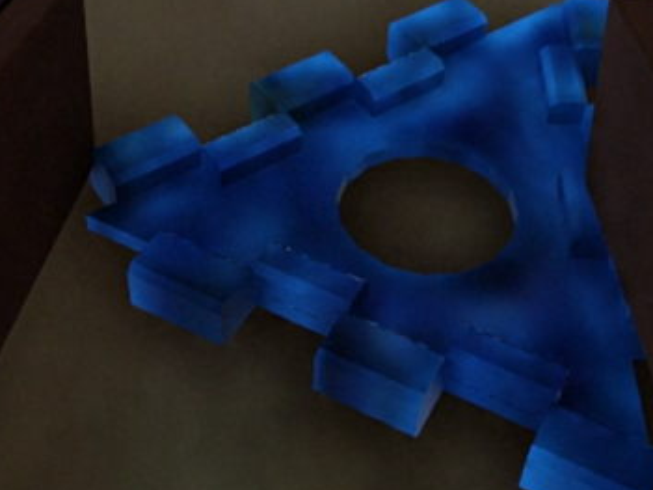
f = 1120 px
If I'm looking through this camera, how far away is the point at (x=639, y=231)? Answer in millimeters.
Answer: Estimated at 68 mm.
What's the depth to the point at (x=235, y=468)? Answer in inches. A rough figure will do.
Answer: Its depth is about 4 in.
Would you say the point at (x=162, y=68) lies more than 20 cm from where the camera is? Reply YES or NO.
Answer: NO
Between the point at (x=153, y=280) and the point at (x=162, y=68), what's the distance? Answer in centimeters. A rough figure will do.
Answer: The distance is about 5 cm.
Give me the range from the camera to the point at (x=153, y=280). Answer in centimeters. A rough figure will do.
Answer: Roughly 8 cm.
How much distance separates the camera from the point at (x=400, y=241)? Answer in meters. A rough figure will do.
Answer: 0.10 m, roughly.
